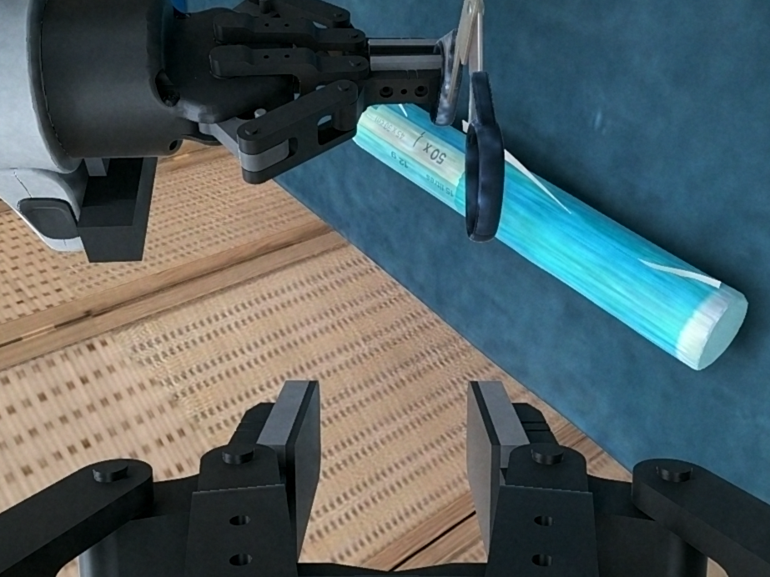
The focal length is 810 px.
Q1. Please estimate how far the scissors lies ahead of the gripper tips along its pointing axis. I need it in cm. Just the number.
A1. 13.7

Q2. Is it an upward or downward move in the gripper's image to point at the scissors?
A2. up

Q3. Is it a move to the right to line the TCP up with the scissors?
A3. yes

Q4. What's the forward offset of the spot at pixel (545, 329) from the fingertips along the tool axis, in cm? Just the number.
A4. 39.3

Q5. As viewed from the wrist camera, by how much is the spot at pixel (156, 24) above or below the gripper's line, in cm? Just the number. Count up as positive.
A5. 10.2

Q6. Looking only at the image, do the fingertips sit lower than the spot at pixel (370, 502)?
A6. no

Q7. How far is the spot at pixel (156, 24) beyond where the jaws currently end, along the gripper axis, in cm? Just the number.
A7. 19.0

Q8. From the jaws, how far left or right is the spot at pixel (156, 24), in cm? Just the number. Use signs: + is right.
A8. -9.9

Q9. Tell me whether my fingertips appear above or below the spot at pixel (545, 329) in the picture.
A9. below

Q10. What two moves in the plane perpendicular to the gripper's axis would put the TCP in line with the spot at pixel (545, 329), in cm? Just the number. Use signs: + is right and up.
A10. 10.5, -8.5

